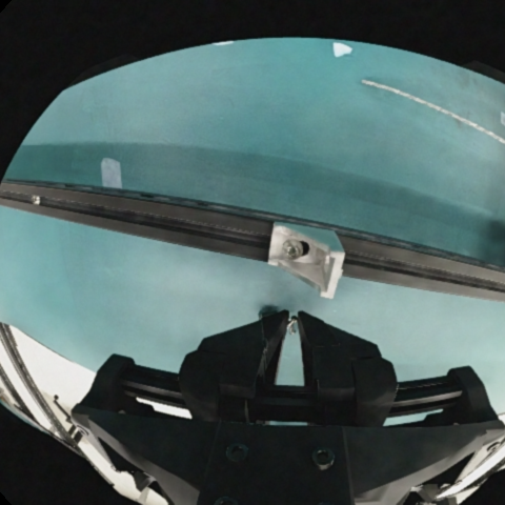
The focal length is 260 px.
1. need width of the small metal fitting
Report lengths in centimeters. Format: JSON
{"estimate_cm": 2.3}
